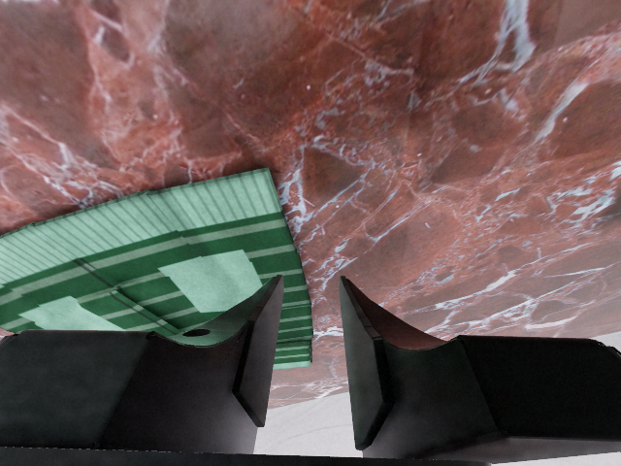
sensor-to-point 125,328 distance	23.7 cm
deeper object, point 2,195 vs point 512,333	point 512,333
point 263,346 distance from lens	9.9 cm
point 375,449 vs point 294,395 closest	point 375,449
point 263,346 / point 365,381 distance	4.0 cm
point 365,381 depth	8.0 cm
